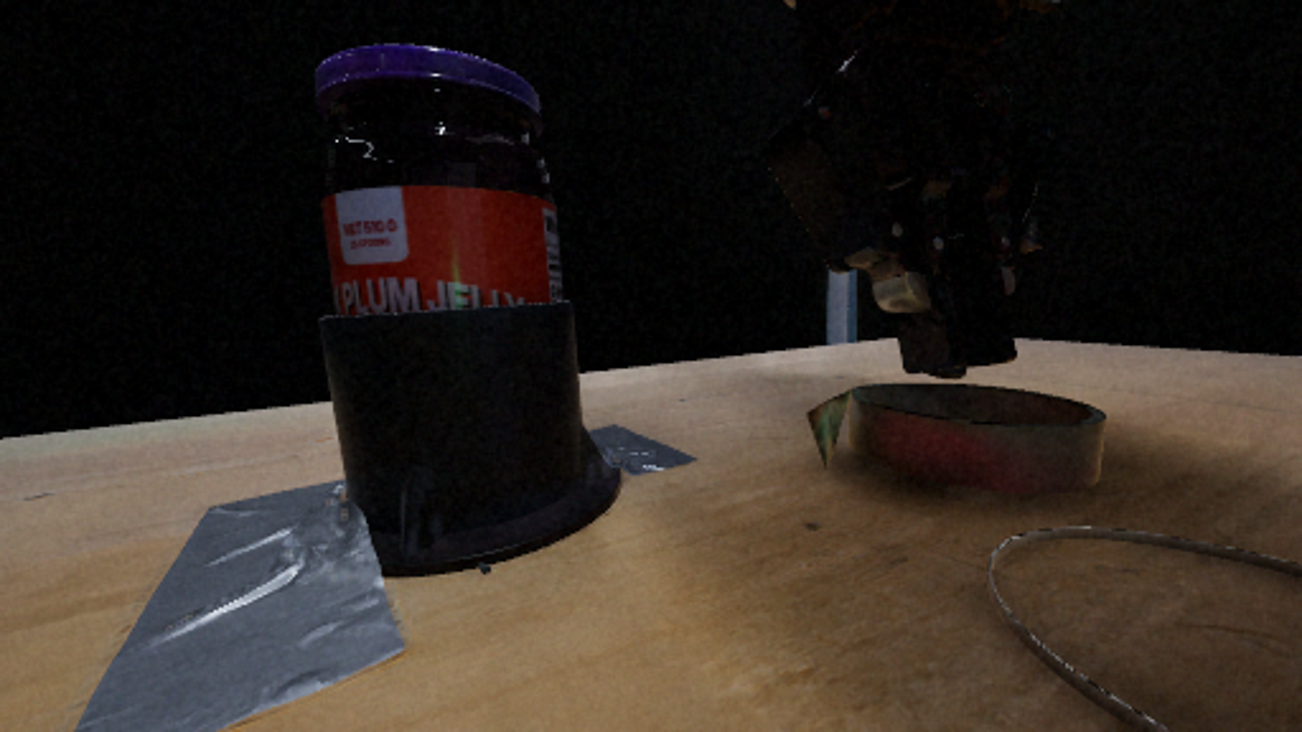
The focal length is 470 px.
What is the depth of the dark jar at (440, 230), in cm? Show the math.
Actual size ≈ 5.9 cm
Edges: (431, 89), (446, 309)
Apparent size = √((446 - 431)² + (309 - 89)²) = 221 px
Distance = focal length × actual size / apparent size = 470 × 5.9 / 221 = 12.5 cm
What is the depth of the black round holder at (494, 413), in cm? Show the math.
Actual size ≈ 6.9 cm
Edges: (456, 310), (497, 563)
Apparent size = √((497 - 456)² + (563 - 310)²) = 256 px
Distance = focal length × actual size / apparent size = 470 × 6.9 / 256 = 12.7 cm
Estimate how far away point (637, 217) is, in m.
0.708
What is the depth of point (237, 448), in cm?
24.3
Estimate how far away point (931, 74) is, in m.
0.182
